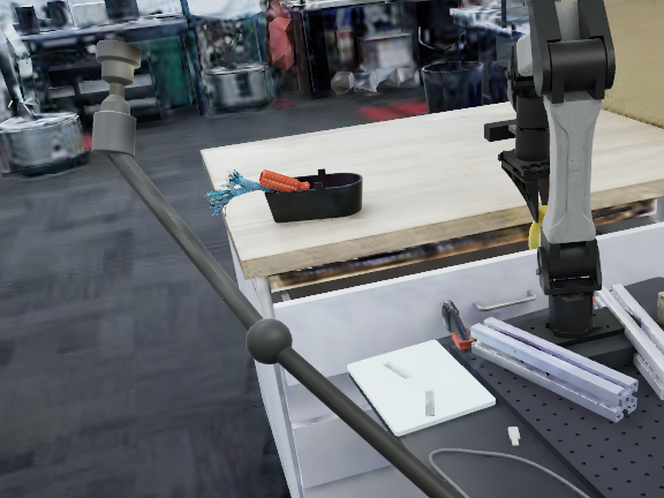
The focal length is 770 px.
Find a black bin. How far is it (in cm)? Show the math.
Pixel: (330, 200)
Edges: (266, 199), (362, 190)
Size in pixels = √((362 - 266)² + (199 - 190)²) = 96 px
Real size ≈ 17.2 cm
Distance = focal length × real size / size in pixels = 770 × 17.2 / 96 = 138.0 cm
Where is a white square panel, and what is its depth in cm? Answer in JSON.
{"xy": [437, 377], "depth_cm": 110.7}
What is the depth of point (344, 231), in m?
1.321
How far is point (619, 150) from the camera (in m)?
1.633
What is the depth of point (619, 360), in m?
1.079
